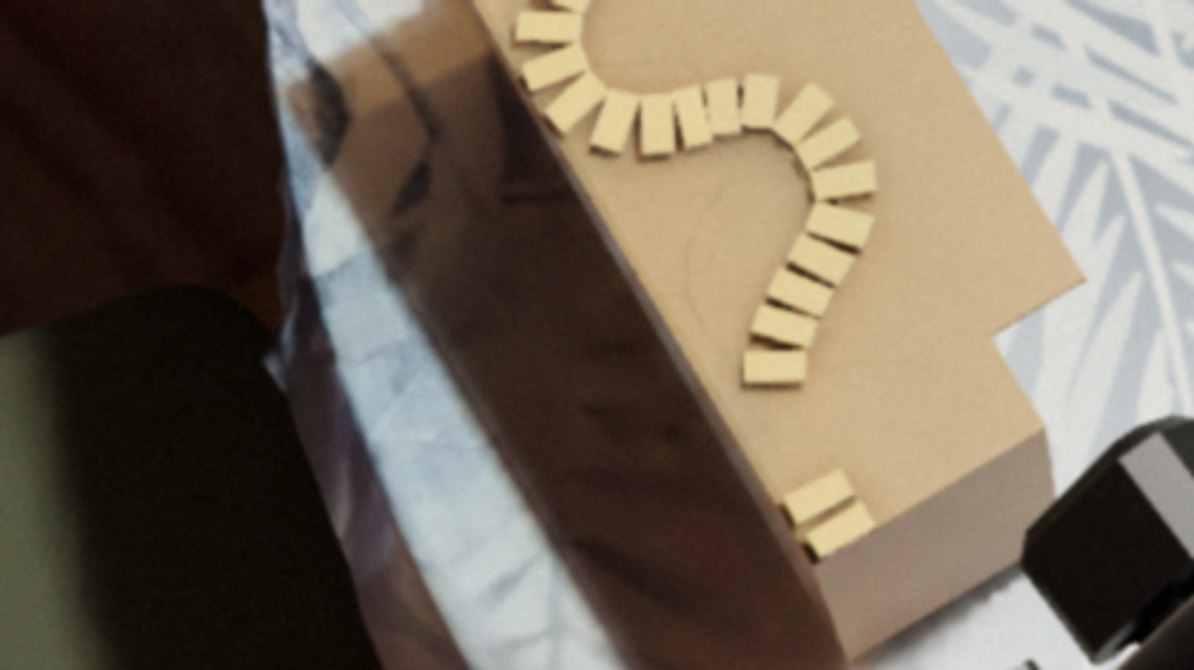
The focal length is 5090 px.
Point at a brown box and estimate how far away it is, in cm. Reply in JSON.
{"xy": [956, 246], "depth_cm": 155.2}
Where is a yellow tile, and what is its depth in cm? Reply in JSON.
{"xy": [602, 138], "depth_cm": 157.0}
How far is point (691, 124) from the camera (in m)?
1.57
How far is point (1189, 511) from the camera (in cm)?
132.1
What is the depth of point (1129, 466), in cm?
132.5
